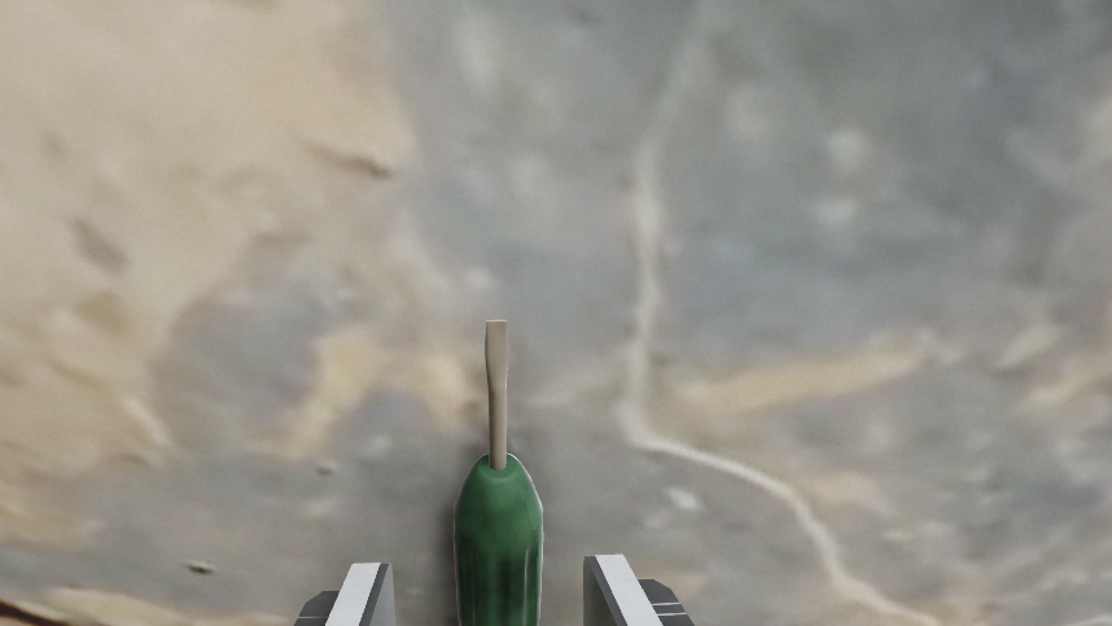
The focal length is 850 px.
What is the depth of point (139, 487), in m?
0.156
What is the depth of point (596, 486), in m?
0.159
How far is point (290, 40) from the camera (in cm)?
10.6
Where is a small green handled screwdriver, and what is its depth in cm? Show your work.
Position in the image: (487, 499)
Edges: (453, 512), (542, 512)
Size in the image = 542 - 453 = 89 px
Real size ≈ 1.5 cm
Depth = focal length × real size / size in the image = 850 × 1.5 / 89 = 14.3 cm
